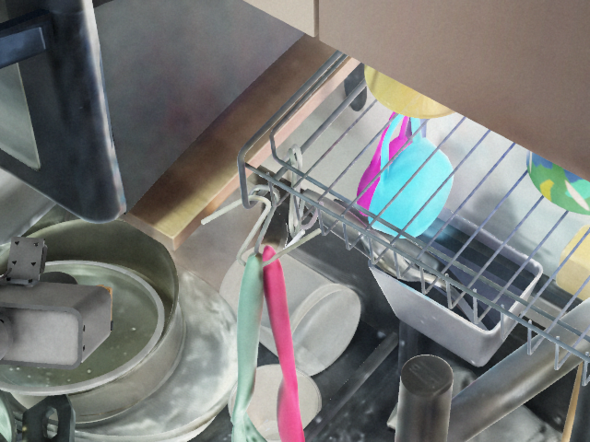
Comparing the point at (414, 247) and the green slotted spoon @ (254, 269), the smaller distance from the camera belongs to the green slotted spoon @ (254, 269).
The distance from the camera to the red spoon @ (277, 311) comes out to 1.30 m.
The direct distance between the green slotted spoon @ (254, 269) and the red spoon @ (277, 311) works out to 0.05 m.
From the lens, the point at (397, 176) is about 1.37 m away.
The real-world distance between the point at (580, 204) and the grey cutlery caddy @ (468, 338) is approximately 0.28 m.
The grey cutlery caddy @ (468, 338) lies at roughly 1.44 m from the camera.
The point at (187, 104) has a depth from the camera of 1.27 m.
